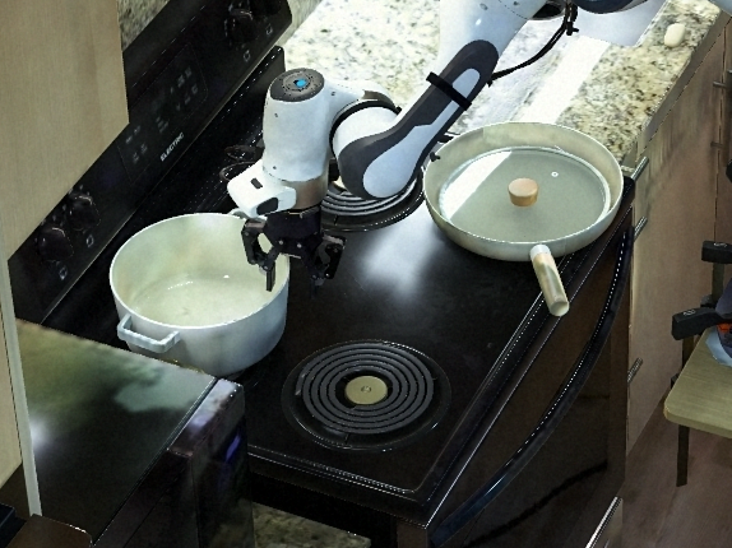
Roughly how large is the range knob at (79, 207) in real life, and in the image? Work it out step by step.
Physical size ≈ 5.3 cm
Endpoints: (74, 192), (86, 229)
Apparent size = √((86 − 74)² + (229 − 192)²) = 39 px
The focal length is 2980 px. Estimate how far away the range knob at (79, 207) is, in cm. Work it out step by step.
Distance from the camera = focal length × physical size / apparent size = 2980 × 5.3 / 39 = 405.0 cm
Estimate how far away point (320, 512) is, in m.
3.931
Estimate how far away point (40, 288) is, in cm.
394.0
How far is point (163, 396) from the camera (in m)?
3.606
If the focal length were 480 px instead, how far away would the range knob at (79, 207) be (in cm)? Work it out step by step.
Distance from the camera = focal length × physical size / apparent size = 480 × 5.3 / 39 = 65.2 cm
